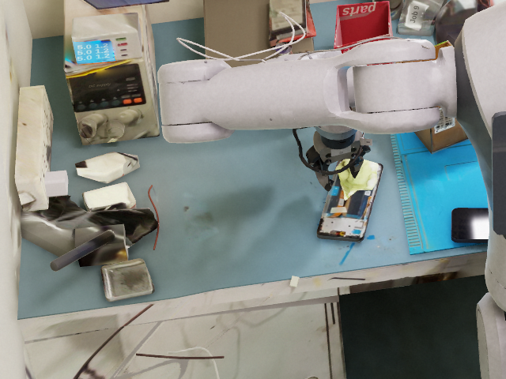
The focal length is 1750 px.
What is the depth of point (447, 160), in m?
2.941
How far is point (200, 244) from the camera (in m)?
2.873
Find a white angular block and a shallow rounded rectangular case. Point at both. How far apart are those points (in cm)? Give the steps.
White angular block: pixel (117, 166), depth ≈ 296.8 cm
Shallow rounded rectangular case: pixel (115, 279), depth ≈ 282.8 cm
Gap in the image plane ≈ 18.5 cm
Depth gap = 296.8 - 282.8 = 14.0 cm
Total distance = sqrt(gap in the image plane^2 + depth gap^2) = sqrt(18.5^2 + 14.0^2) = 23.2 cm
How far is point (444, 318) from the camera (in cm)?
366.3
